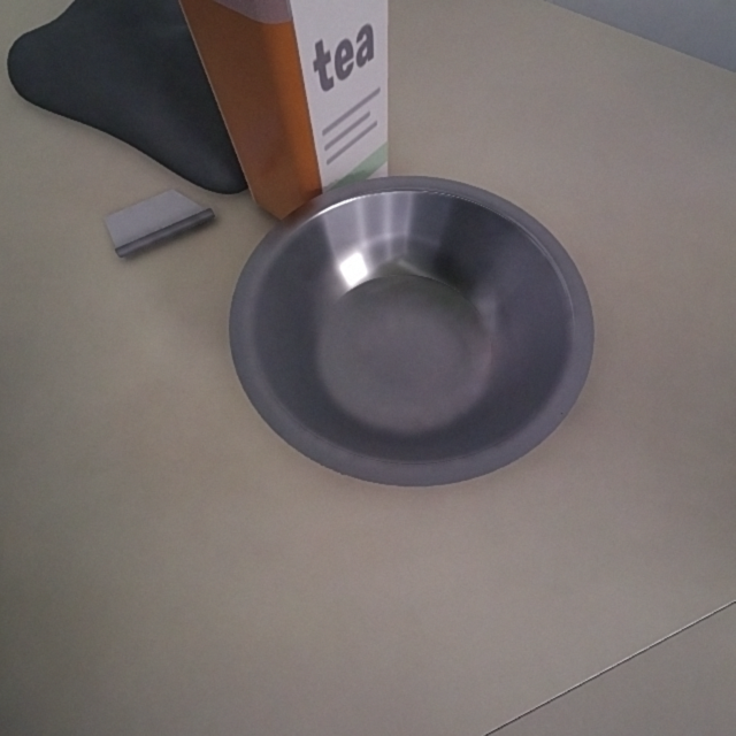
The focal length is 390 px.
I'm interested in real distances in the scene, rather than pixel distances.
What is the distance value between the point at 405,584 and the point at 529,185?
0.911ft

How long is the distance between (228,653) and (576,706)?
15.2 centimetres

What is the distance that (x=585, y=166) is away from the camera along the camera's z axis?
29.7 centimetres

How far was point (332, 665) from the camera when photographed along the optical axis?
17.5 cm

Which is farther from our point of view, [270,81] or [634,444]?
[634,444]

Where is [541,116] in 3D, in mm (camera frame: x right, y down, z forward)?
(141, -205, 322)

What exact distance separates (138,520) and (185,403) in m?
0.07

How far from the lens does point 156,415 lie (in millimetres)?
227

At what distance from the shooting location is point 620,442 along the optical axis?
0.690ft

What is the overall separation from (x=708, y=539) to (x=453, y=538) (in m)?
0.12

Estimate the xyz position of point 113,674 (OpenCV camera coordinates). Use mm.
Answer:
(-114, 137, 176)

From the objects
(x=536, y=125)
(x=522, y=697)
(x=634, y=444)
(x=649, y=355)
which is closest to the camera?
(x=522, y=697)

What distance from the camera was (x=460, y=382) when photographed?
0.23 m

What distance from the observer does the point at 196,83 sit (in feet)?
0.96

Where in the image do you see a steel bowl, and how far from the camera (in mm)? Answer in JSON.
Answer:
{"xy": [382, 290], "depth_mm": 252}

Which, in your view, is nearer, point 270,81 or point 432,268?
point 270,81

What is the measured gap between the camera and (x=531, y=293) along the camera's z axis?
0.693ft

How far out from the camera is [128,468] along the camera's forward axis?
0.21 meters
